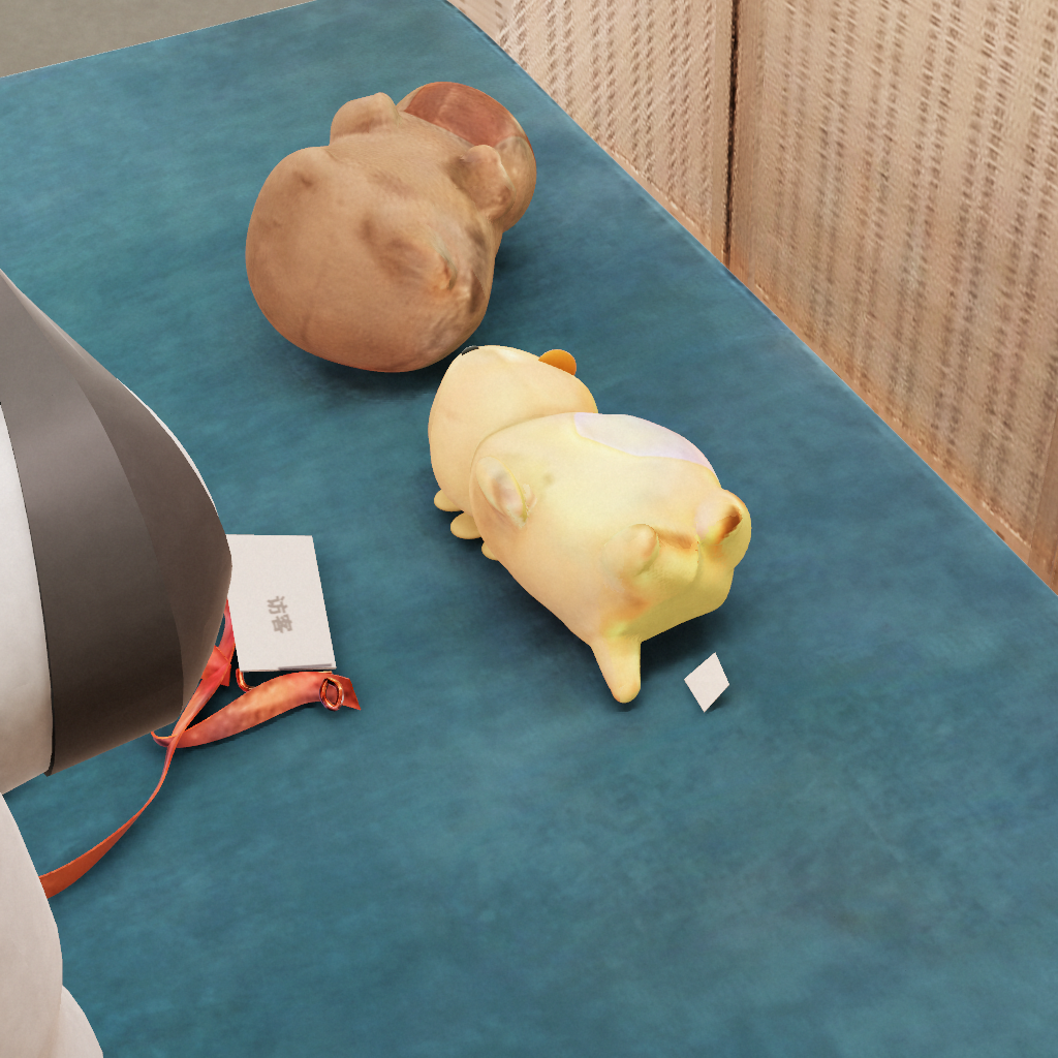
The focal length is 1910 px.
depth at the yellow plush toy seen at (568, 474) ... 91.5 centimetres
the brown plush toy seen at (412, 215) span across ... 13.8 centimetres
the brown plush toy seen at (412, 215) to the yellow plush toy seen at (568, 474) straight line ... 22.8 centimetres
